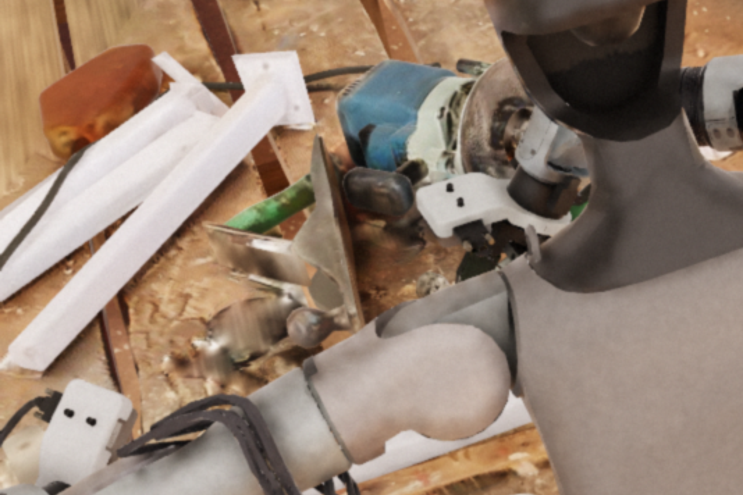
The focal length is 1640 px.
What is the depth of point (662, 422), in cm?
89.1
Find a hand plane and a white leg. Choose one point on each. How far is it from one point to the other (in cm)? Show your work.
Hand plane: pixel (319, 237), depth ≈ 144.2 cm
White leg: pixel (78, 302), depth ≈ 147.6 cm
Gap in the image plane ≈ 22.9 cm
Depth gap = 147.6 − 144.2 = 3.4 cm
Total distance = √(gap in the image plane² + depth gap²) = √(22.9² + 3.4²) = 23.2 cm
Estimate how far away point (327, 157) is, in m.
1.587
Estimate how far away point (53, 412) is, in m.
1.119
